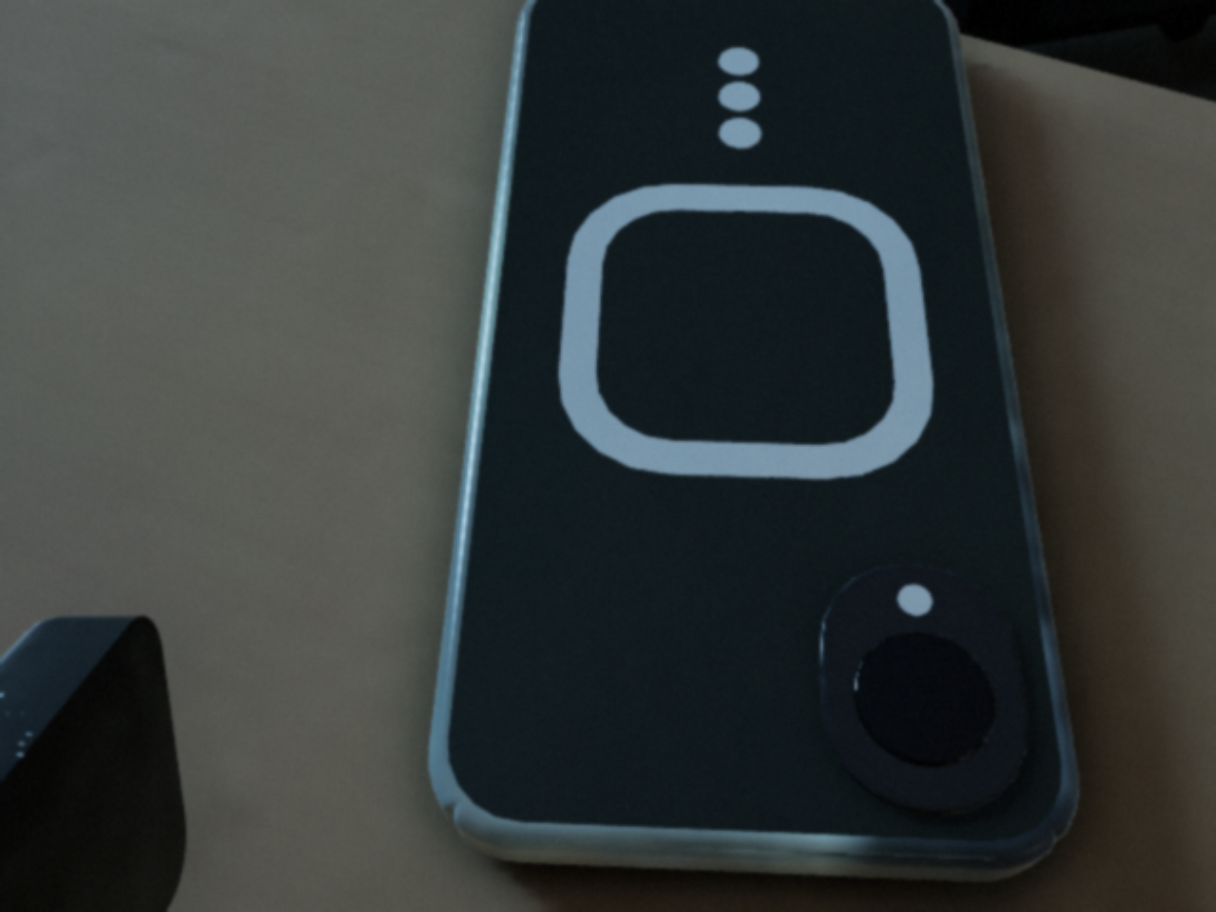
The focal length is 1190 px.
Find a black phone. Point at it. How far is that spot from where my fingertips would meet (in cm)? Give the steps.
Where the fingertips would meet: pixel (747, 641), depth ≈ 9.7 cm
Black phone: pixel (692, 519), depth ≈ 14.9 cm
Ahead = object depth − fingertip depth = 14.9 − 9.7 = 5.2 cm
Right of the fingertips ≈ -0.1 cm
Down from the fingertips ≈ -0.7 cm
Straight-line distance = √(ahead² + right² + down²) = √(5.2² + (-0.1)² + (-0.7)²) = 5.2 cm
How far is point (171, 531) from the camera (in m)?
0.16
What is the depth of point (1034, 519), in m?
0.15
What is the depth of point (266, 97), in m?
0.20
